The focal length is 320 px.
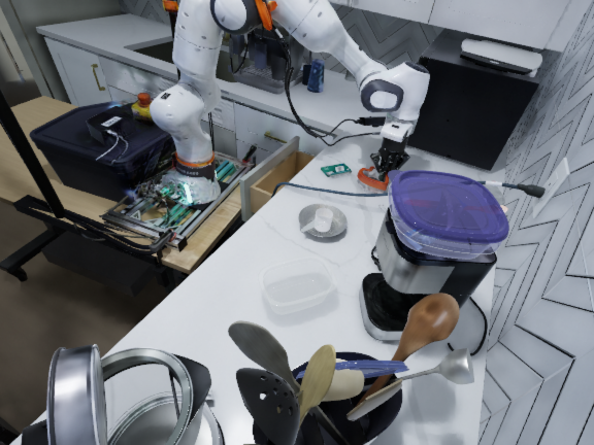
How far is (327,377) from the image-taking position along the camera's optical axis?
330mm

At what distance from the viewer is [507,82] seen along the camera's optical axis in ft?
3.147

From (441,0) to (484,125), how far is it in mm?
508

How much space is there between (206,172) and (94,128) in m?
0.355

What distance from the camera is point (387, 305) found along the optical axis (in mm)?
651

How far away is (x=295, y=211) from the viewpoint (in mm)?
919

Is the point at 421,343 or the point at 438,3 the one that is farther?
the point at 438,3

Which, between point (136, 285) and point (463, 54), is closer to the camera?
point (463, 54)

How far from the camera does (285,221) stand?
0.884 m

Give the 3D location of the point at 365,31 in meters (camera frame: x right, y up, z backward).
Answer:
(0.357, 0.988, -1.641)

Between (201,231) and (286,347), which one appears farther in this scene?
(201,231)

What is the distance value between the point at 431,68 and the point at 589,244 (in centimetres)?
80.9

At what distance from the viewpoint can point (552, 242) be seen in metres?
0.556

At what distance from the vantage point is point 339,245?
32.77 inches

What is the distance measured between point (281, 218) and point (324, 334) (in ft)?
1.162

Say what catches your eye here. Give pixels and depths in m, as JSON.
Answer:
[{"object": "white black slab", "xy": [503, 63], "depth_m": 0.986}, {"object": "open lunch box", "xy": [310, 286], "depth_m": 0.729}, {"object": "purple container lid", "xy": [417, 196], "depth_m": 0.506}, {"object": "black slotted spoon", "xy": [259, 380], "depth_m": 0.254}, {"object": "wooden spoon", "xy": [437, 318], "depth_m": 0.432}, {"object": "black box", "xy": [102, 123], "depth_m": 1.049}]

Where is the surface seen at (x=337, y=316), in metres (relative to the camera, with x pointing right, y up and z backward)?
(0.088, -0.202, -0.679)

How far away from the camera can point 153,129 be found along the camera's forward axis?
115.8 cm
